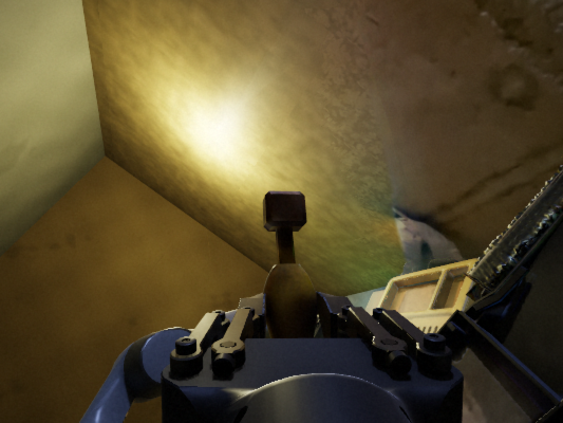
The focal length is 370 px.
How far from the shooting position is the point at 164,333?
560 millimetres

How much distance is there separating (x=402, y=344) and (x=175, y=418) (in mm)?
72

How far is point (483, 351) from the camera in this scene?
32.0 centimetres

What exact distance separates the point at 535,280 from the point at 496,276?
72 mm

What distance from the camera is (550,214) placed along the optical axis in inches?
14.55

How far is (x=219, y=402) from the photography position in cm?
10.0

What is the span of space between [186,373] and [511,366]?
0.282m

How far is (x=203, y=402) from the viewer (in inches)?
3.97

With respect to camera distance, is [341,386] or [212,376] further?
[212,376]

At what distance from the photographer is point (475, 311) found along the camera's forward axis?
34.3 cm

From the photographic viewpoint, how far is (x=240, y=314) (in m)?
0.147

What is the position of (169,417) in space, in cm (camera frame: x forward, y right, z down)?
(10.8, -3.3, 6.0)

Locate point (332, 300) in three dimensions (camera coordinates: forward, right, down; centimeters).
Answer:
(19.0, 2.6, 4.6)

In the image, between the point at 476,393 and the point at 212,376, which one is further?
the point at 476,393

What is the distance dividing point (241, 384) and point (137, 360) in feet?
1.587

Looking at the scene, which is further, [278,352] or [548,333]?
[548,333]

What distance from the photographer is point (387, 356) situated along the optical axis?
0.115 m
